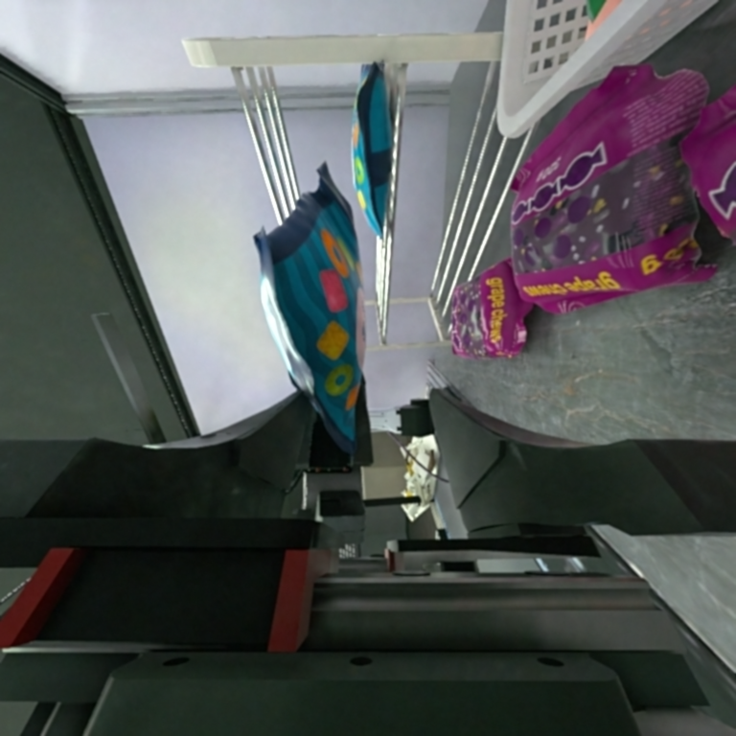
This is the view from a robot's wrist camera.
Estimate the camera's range to the blue candy bag @ column 373, row 198.
Approx. 299 millimetres.
Camera-to-spot at pixel column 602, row 108 range?
Approx. 156 millimetres.
Find the distance between the spot at pixel column 300, row 468 and the purple candy bag @ column 572, row 243.
Approx. 308 millimetres.
is the spot at pixel column 459, row 503 more distant from the lens than the white plastic basket @ column 519, row 101
(yes/no)
No.
How far does the blue candy bag @ column 373, row 198 sit from the white plastic basket @ column 519, row 101?
Approx. 165 millimetres.
depth check: the spot at pixel column 626, row 205 beyond the purple candy bag @ column 572, row 243? (yes/no)
No.
